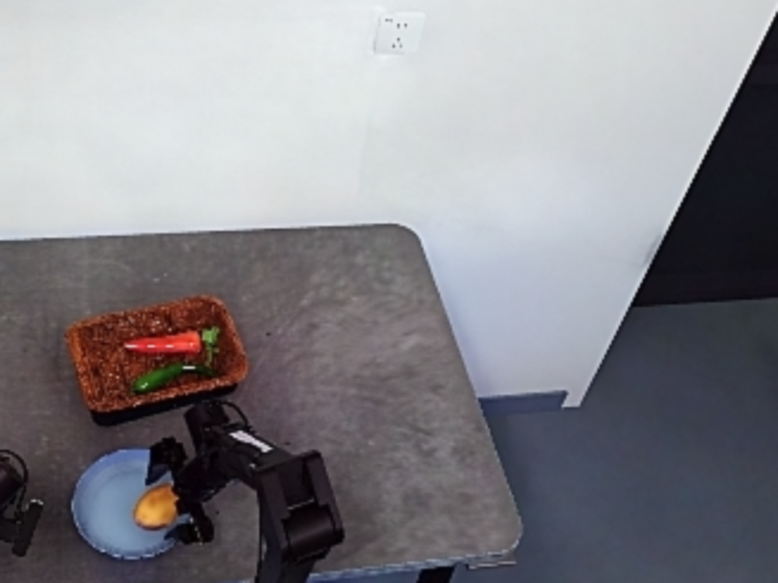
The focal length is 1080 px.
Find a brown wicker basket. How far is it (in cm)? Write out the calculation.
Position in the image: (86, 336)
Endpoints: (76, 370), (237, 334)
Size in the image = sqrt((237 - 76)**2 + (370 - 334)**2) = 165 px
Physical size ~ 28.9 cm
Distance = focal length * physical size / size in the image = 1080 * 28.9 / 165 = 189.2 cm
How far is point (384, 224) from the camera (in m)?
2.302
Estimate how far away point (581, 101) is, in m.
2.164
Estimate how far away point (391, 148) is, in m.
2.157
